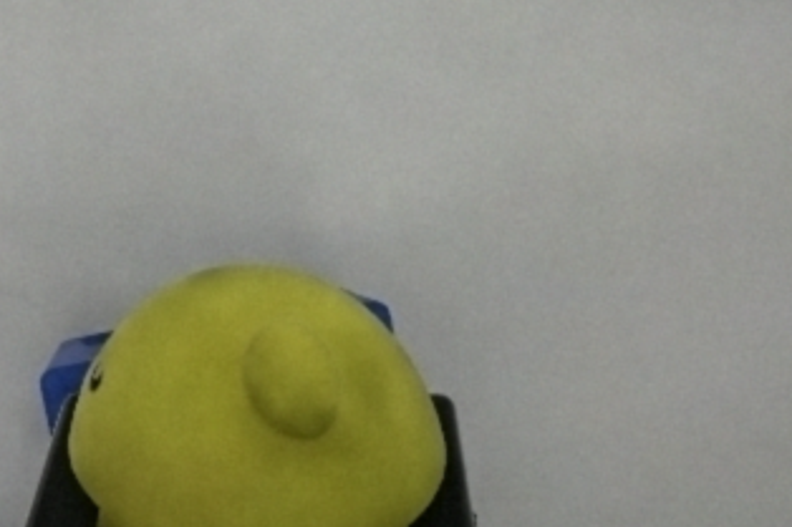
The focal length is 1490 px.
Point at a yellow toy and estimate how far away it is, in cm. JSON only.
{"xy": [281, 404], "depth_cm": 13.5}
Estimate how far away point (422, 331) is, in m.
0.280
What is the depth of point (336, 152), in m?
0.278
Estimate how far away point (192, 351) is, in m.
0.145
